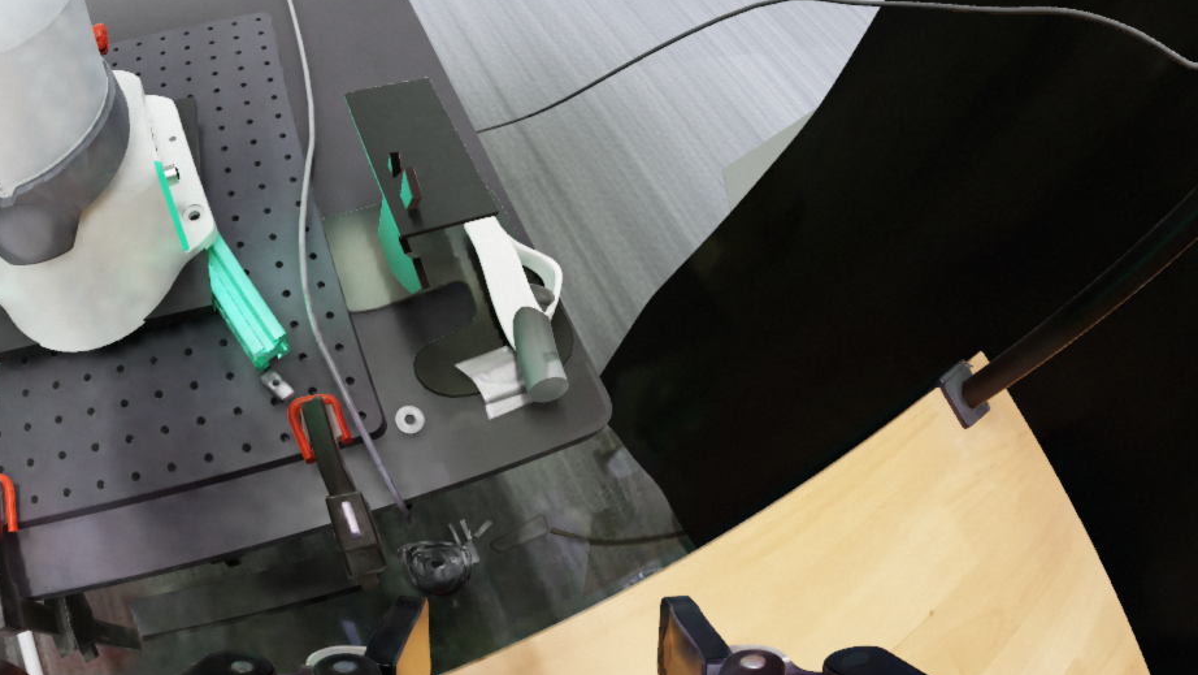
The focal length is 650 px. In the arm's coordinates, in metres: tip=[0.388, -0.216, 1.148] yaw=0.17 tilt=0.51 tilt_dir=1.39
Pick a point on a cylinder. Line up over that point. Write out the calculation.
Cylinder: pixel (524, 315)
Spot straight below the gripper: (419, 651)
Gap right in the picture ≈ 0.028 m
Gap up in the picture ≈ 0.207 m
Picture right, in the arm's axes = (cos(yaw), sin(yaw)) = (cos(0.17), sin(0.17)) = (0.986, 0.169)
Picture up, in the arm's axes = (-sin(yaw), cos(yaw)) = (-0.169, 0.986)
Move = gap right × picture right + gap up × picture up = 0.028 × (0.986, 0.169) + 0.207 × (-0.169, 0.986) = (-0.007, 0.209) m
Target = tip + move = (0.388, -0.216) + (-0.007, 0.209) = (0.381, -0.007) m
Distance to move = √((-0.007)² + 0.209²) = 0.209 m
Lined up before the move (within 0.02 m)? 0.209 ≥ 0.02, so no
